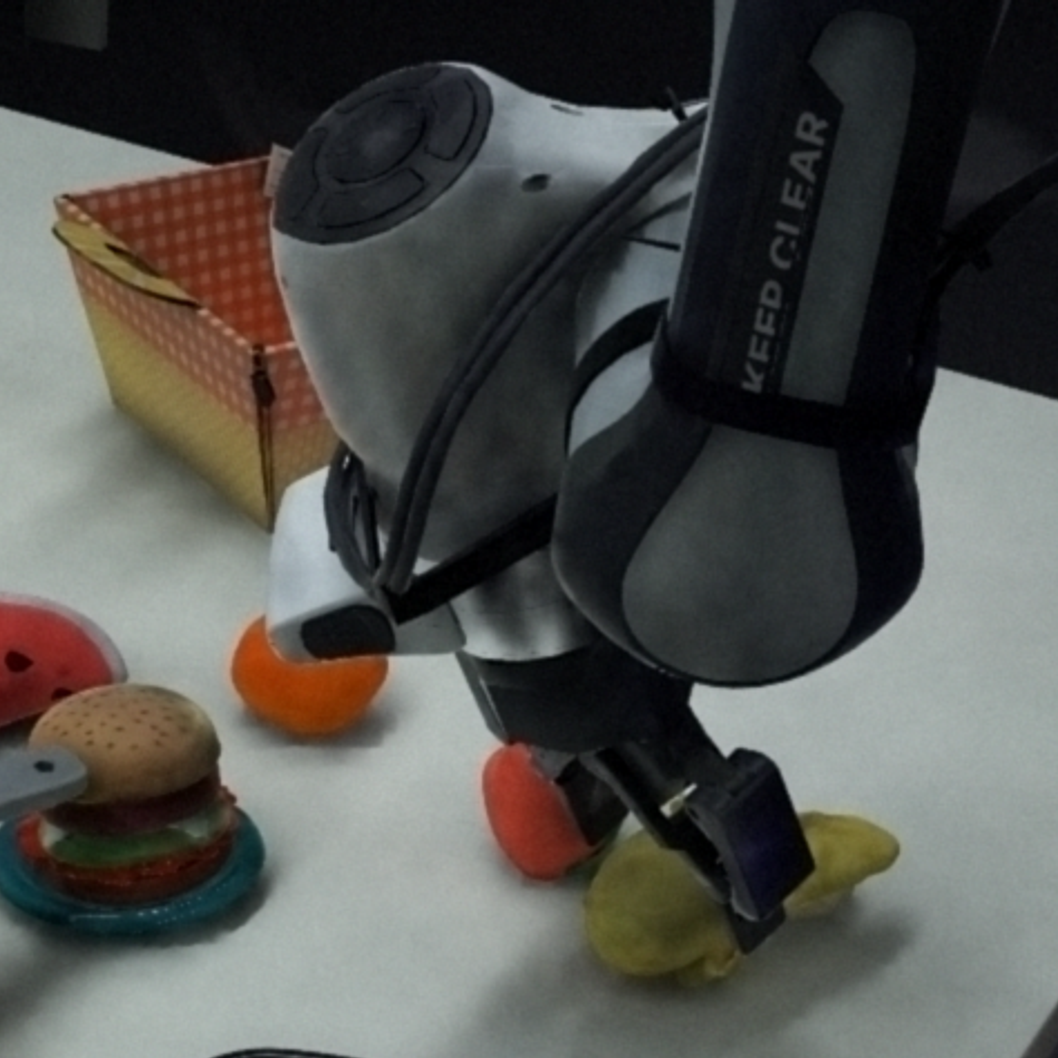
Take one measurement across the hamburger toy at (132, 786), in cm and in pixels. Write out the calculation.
Real span ≈ 8.0 cm
Edge pixels: (116, 908), (146, 685)
Span in pixels = √((146 - 116)² + (908 - 685)²) = 225 px
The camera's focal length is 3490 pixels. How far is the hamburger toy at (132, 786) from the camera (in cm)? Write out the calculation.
Depth = focal length × real span / span in pixels = 3490 × 8.0 / 225 = 124.1 cm
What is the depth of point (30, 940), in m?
1.227
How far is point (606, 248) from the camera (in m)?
0.975
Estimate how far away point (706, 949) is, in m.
1.215
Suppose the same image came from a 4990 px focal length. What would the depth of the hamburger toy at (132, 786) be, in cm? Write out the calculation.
Depth = focal length × real span / span in pixels = 4990 × 8.0 / 225 = 177.4 cm
